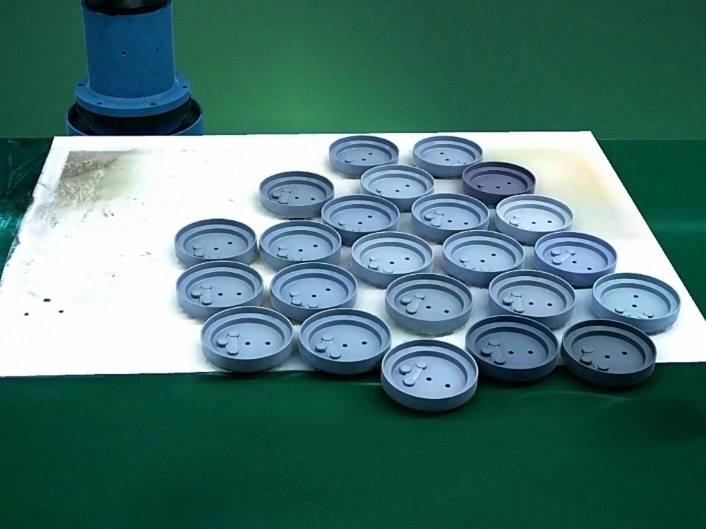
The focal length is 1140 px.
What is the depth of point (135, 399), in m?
0.74
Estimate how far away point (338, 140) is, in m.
1.05
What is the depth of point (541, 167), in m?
1.04
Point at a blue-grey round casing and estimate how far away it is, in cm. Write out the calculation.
Location: (507, 290)
Endpoints: (488, 286), (574, 307)
Span in pixels = √((574 - 488)² + (307 - 286)²) = 89 px
Real span ≈ 6.5 cm
Depth = focal length × real span / span in pixels = 1140 × 6.5 / 89 = 83.3 cm
